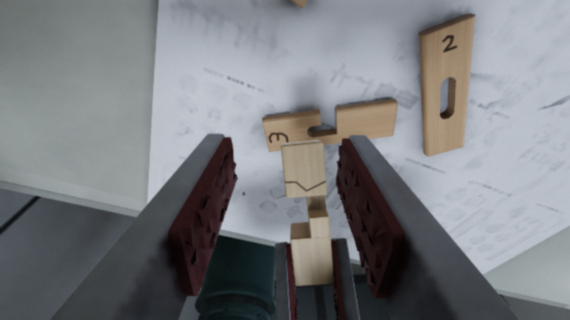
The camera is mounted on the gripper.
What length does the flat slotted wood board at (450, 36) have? Around 9.2 centimeters, longest side.
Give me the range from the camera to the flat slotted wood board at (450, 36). Close to 13.6 centimeters.
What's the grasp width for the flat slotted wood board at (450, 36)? About 3.1 centimeters across.
